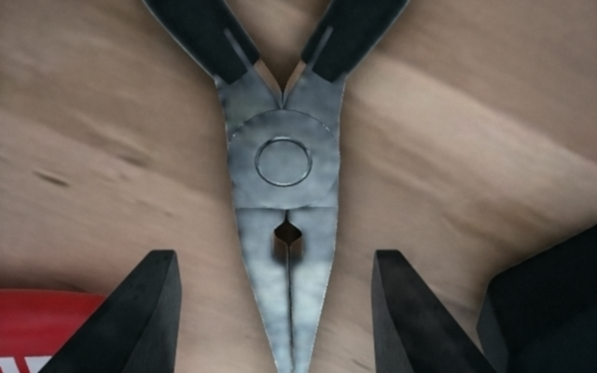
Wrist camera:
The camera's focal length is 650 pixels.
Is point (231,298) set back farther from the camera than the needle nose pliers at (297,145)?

yes

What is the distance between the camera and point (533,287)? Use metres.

0.133 m

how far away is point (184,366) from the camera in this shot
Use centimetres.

16.1 cm

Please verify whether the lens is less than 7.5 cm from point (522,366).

no

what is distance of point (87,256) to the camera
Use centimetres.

14.4 cm

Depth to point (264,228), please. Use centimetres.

12.5 cm

